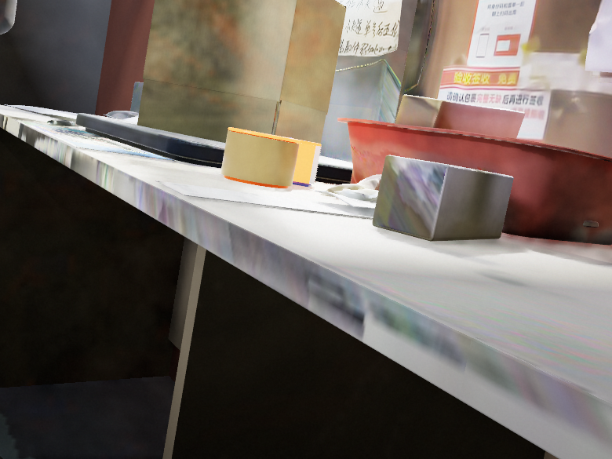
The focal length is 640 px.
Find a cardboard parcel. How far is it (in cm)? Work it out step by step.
Location: (439, 202)
Opposite edges: (435, 240), (449, 164)
Size in the image = √((449 - 435)² + (240 - 164)²) = 77 px
Real size ≈ 6.0 cm
Distance from the camera = focal length · real size / size in the image = 640 · 6.0 / 77 = 49.9 cm
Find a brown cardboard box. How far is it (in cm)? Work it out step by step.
Location: (213, 41)
Opposite edges: (148, 41), (335, 70)
Size in the image = √((335 - 148)² + (70 - 41)²) = 189 px
Real size ≈ 29.7 cm
Distance from the camera = focal length · real size / size in the image = 640 · 29.7 / 189 = 100.6 cm
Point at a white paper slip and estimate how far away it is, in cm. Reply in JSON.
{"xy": [269, 199], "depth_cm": 56.4}
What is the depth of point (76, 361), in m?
1.817
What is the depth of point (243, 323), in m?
0.562
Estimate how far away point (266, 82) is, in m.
0.937
